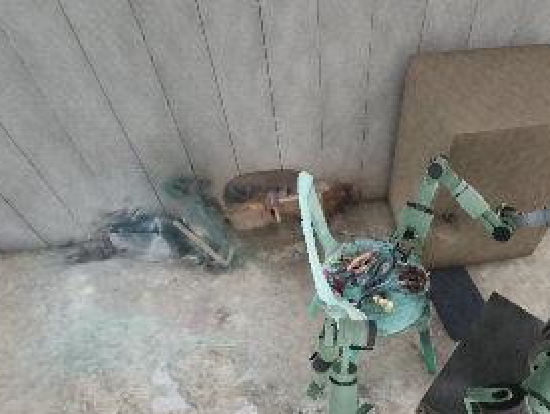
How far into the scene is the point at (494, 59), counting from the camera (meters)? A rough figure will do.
1.6 metres

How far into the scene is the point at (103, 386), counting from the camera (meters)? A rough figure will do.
1.8 metres

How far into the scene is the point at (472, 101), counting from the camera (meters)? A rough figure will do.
1.4 metres

